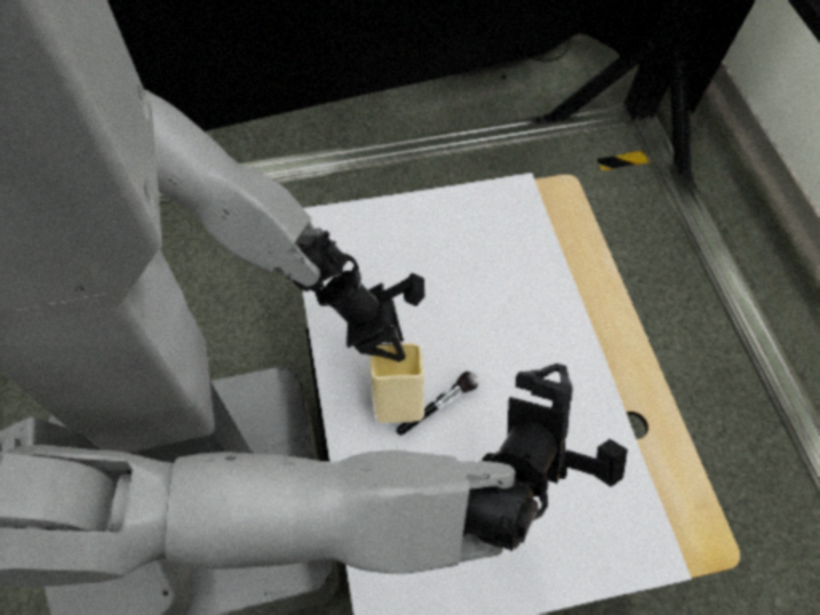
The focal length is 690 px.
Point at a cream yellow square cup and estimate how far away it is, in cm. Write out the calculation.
Pixel: (388, 393)
Edges: (371, 382), (424, 382)
Size in pixels = 424 - 371 = 53 px
Real size ≈ 8.1 cm
Depth = focal length * real size / size in pixels = 690 * 8.1 / 53 = 105.5 cm
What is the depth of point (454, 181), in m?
2.201
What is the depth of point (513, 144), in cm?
226.9
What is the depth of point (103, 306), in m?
0.662
